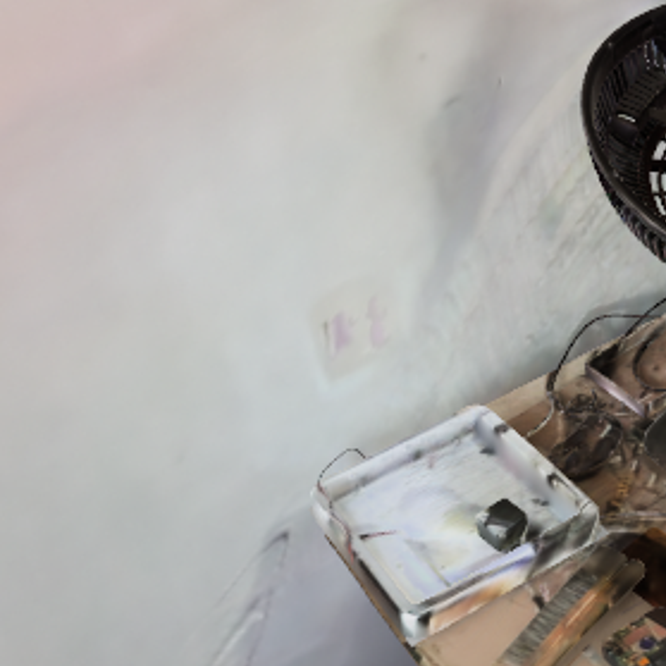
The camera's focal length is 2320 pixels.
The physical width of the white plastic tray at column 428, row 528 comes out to 0.7 feet.
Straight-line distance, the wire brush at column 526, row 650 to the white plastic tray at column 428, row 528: 0.7 feet.
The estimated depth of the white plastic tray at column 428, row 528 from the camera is 7.3 feet.
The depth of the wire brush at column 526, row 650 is 6.7 feet.
